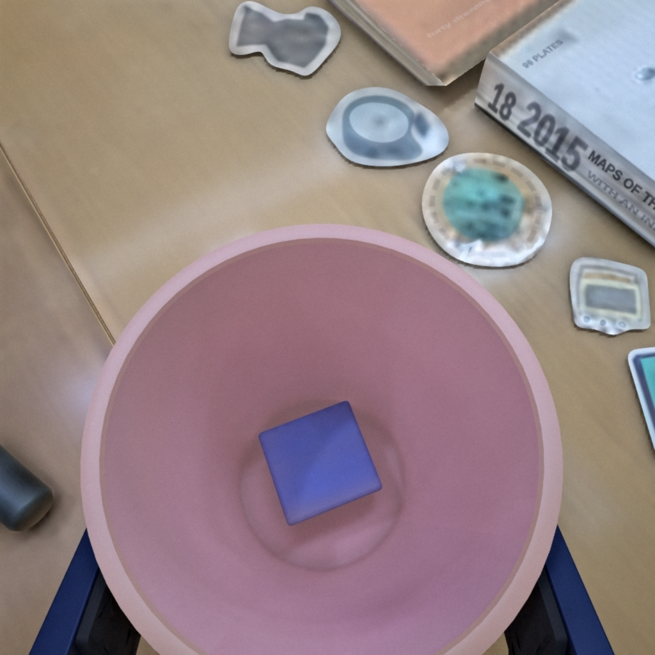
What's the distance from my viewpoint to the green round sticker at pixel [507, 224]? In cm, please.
~24.4 cm

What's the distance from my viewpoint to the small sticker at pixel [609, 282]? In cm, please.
~23.4 cm

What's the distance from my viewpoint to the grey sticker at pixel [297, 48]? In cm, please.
~28.0 cm

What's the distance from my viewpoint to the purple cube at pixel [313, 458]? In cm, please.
~15.3 cm

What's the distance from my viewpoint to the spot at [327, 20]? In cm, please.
~28.7 cm

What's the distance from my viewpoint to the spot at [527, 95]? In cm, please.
~23.9 cm

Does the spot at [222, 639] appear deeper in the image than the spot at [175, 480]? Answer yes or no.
no

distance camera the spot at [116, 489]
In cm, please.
~8.7 cm

